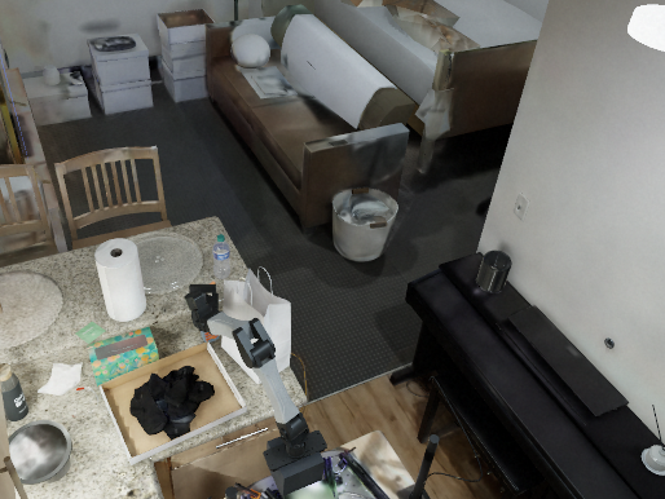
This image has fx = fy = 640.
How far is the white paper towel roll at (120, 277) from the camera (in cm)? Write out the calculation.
Real size ≈ 31.1 cm
Edges: (113, 239), (129, 320)
Size in pixels = √((129 - 113)² + (320 - 239)²) = 83 px
Depth = focal length × real size / size in pixels = 640 × 31.1 / 83 = 239.8 cm
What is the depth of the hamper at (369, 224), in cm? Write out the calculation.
Real size ≈ 38.3 cm
Edges: (332, 224), (393, 224)
Size in pixels = 393 - 332 = 61 px
Depth = focal length × real size / size in pixels = 640 × 38.3 / 61 = 401.8 cm
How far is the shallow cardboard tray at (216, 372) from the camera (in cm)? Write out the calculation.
Real size ≈ 40.7 cm
Edges: (115, 425), (227, 373)
Size in pixels = √((227 - 115)² + (425 - 373)²) = 123 px
Depth = focal length × real size / size in pixels = 640 × 40.7 / 123 = 211.8 cm
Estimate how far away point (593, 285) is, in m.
2.51
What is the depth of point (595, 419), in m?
2.40
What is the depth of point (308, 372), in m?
3.42
